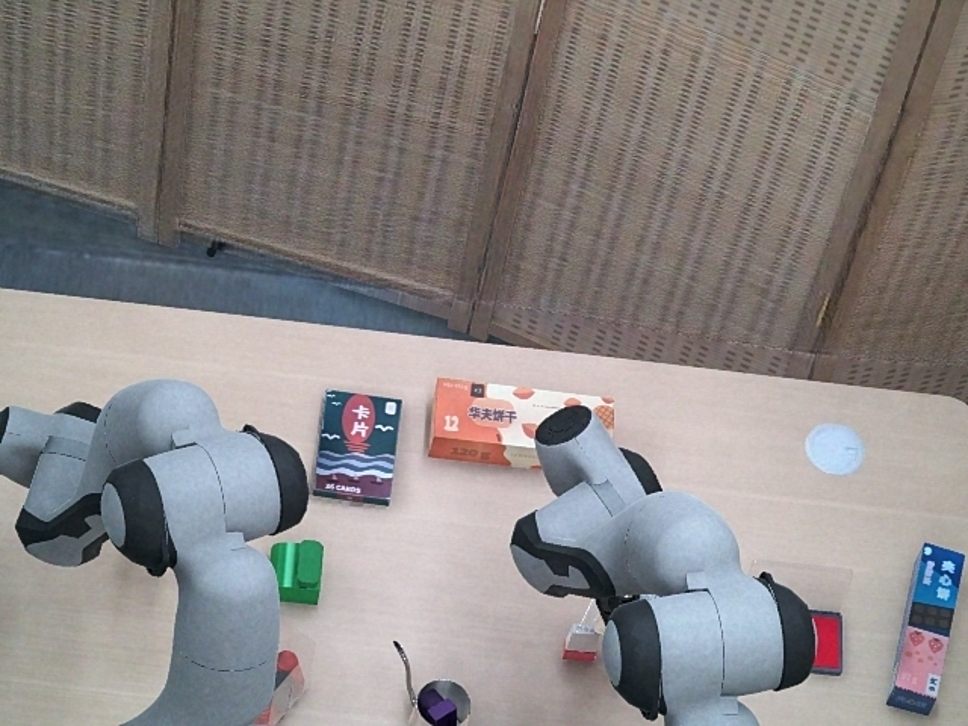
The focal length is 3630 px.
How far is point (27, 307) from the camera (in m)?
4.560
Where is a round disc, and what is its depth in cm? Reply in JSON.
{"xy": [828, 457], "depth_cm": 459.3}
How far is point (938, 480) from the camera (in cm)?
459.8
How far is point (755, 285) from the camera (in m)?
5.107
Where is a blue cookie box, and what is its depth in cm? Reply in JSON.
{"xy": [921, 642], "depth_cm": 441.6}
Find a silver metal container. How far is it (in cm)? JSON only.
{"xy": [446, 691], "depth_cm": 429.2}
